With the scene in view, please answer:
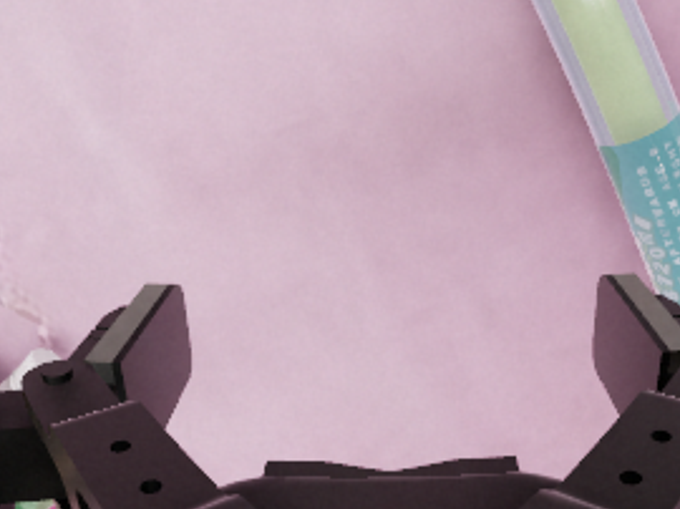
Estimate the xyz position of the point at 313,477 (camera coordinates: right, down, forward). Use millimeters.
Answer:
(-3, 27, 84)

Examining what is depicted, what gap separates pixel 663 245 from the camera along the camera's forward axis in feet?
0.66

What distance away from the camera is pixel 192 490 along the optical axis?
2.83 inches

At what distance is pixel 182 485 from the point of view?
7.3 centimetres

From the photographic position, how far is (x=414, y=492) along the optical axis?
7.9 centimetres

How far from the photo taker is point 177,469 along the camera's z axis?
7.5 centimetres

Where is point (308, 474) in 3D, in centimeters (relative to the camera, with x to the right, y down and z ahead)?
(-0.4, 2.7, 8.5)

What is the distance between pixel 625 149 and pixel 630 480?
0.14 meters

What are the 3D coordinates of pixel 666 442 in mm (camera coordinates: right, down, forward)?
(36, 22, 73)

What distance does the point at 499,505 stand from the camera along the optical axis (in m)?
0.08

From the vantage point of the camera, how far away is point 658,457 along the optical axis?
71 millimetres

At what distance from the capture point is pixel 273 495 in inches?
3.16

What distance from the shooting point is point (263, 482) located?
8.3 centimetres
